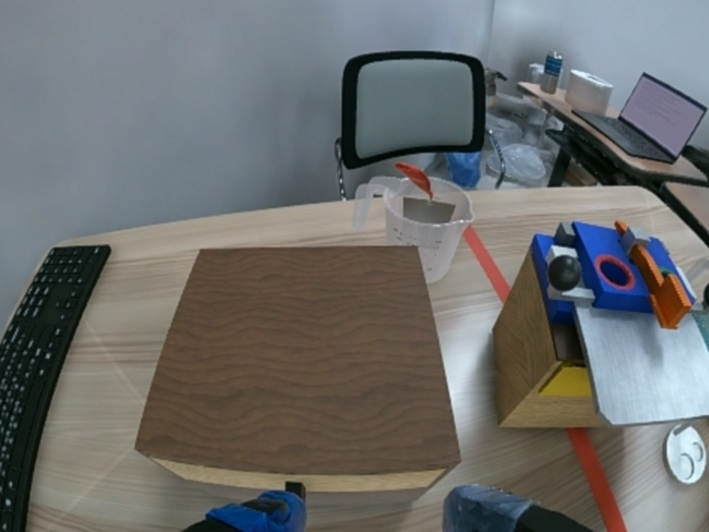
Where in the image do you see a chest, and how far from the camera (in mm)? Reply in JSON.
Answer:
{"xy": [242, 394], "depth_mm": 156}

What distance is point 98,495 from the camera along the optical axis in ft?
0.644

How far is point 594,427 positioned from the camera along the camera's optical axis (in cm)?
24.9

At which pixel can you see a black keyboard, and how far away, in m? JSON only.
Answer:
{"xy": [12, 420], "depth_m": 0.209}

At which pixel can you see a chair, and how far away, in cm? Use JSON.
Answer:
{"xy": [418, 105], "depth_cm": 88.7}

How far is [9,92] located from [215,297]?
0.503m

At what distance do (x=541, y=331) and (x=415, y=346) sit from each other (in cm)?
10.2

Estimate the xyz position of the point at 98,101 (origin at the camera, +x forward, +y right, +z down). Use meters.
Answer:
(0.428, -0.426, -0.271)

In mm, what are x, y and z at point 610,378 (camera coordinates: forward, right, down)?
(151, 141, 63)

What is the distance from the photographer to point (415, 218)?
31.8 cm

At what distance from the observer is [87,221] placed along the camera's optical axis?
0.501 meters

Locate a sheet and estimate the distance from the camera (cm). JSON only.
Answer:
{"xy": [627, 358], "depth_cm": 15.8}

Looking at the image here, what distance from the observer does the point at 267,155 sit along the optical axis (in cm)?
85.5

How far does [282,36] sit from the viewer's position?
2.314 ft

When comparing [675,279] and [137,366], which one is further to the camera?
[137,366]

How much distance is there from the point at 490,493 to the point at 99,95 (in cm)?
66.7

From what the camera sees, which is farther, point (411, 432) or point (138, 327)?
point (138, 327)

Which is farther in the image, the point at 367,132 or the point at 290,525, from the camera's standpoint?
the point at 367,132

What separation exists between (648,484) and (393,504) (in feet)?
0.794

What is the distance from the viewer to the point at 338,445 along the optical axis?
139 mm

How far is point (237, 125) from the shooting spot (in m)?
0.726

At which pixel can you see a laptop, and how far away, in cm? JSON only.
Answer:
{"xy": [661, 107], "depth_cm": 72.9}
